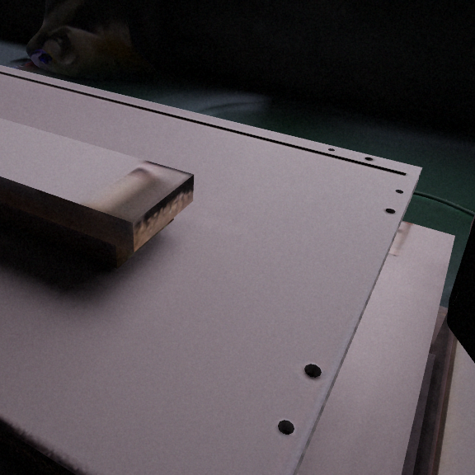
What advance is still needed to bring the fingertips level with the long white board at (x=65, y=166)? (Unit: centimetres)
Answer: 20.2 centimetres.
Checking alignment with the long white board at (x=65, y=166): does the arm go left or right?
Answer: Left.
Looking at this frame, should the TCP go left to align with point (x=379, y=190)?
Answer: No.
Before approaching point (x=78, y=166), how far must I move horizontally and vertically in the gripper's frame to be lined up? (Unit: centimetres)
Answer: Left 7.2 centimetres, down 5.3 centimetres.
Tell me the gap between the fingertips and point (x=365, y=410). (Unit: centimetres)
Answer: 33.8 centimetres.
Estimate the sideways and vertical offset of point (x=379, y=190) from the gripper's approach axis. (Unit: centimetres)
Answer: Right 12.7 centimetres, down 9.0 centimetres.
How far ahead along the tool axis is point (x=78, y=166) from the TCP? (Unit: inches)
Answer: 8.0 inches.
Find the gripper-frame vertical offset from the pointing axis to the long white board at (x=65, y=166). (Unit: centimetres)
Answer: Down 5.3 centimetres.
